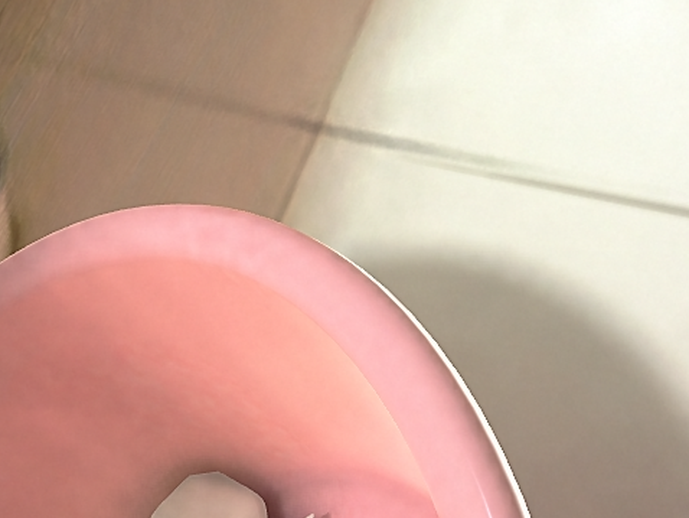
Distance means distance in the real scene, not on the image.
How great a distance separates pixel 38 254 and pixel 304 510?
130 millimetres

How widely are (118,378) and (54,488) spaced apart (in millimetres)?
55

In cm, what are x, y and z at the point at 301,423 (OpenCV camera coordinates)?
(-1.3, 5.3, 34.4)

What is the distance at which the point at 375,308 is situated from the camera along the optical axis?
231 mm

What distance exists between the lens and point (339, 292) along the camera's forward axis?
9.39 inches

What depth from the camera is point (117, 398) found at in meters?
0.359

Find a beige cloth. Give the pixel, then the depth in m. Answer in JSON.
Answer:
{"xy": [216, 512], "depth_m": 0.367}

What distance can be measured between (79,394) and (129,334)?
0.038m

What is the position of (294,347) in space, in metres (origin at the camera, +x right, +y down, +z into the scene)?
(-0.013, 0.024, 0.291)

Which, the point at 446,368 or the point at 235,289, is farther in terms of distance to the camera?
the point at 235,289

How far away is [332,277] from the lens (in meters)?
0.242

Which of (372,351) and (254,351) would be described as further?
(254,351)

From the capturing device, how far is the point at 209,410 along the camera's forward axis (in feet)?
1.169

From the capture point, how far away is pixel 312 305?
24.5 cm

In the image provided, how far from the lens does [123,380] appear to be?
1.155 ft

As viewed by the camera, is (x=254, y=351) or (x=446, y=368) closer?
(x=446, y=368)

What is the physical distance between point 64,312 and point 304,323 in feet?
0.340

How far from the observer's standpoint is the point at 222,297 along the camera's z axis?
0.964 ft
